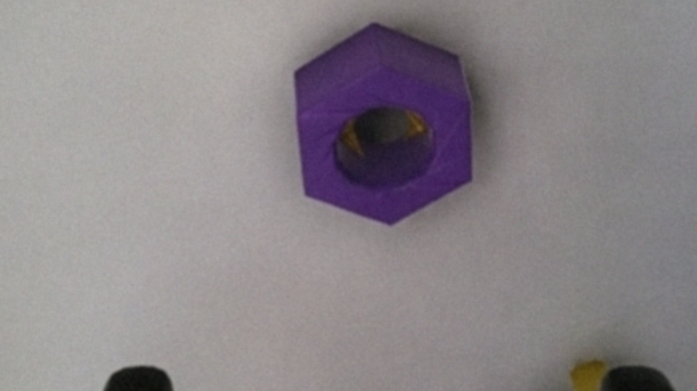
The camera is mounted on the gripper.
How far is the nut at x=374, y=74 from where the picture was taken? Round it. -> Approx. 16 centimeters
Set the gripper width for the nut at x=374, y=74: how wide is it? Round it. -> Approx. 2 centimeters
